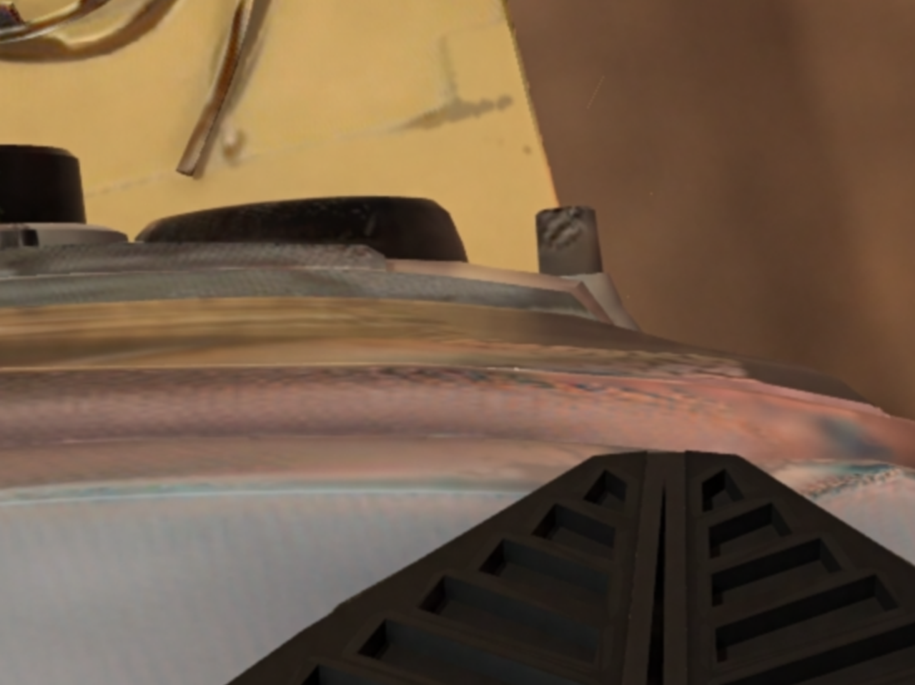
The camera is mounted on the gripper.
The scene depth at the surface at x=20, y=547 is 14.7 cm.
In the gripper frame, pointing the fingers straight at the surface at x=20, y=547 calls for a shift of 5.7 cm to the left and 1.4 cm down.
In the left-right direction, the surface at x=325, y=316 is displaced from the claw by 4.6 cm to the left.
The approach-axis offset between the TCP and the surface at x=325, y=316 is 11.1 cm.
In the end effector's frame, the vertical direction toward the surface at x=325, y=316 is down.
